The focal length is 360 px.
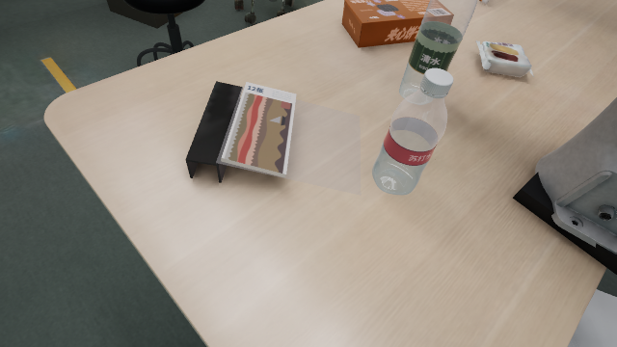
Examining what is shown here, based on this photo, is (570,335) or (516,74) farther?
(516,74)

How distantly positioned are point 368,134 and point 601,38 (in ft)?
2.318

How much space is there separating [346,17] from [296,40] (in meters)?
0.119

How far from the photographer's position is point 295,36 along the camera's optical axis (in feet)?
2.341

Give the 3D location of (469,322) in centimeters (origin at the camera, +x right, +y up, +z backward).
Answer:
(17.2, -16.0, -38.2)

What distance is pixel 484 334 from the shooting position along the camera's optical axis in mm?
375

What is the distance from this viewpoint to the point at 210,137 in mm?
465

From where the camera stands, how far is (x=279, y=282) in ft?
1.279

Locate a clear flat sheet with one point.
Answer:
(316, 141)

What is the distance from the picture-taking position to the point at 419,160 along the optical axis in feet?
1.385

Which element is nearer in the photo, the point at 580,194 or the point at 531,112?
the point at 580,194

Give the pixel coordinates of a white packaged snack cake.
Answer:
(515, 62)

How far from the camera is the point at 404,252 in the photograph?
429mm

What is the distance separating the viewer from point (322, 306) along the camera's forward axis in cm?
37.8

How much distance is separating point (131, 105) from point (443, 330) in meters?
0.521

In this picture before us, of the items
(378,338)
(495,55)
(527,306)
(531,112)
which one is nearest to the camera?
(378,338)

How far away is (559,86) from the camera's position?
2.262 ft

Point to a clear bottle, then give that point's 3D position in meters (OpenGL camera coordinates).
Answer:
[395,159], at (0.105, 0.017, -0.429)

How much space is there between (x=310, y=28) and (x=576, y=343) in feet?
3.306

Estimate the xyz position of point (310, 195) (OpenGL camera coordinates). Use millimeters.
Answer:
(3, -29, -469)
